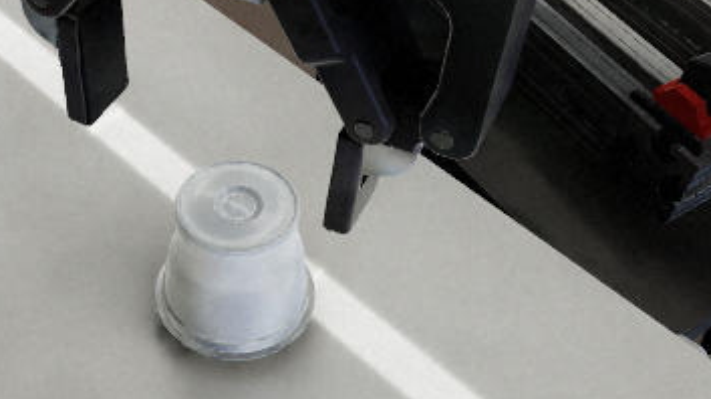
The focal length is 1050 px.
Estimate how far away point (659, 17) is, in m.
0.509
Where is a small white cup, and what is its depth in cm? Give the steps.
Position in the image: (246, 208)
Edge pixels: (235, 159), (235, 360)
Apparent span = 360 - 159 = 201 px
Real span ≈ 6.2 cm
Distance = focal length · real span / apparent span = 1050 · 6.2 / 201 = 32.4 cm
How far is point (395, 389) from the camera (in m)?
0.331
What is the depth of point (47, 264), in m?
0.351
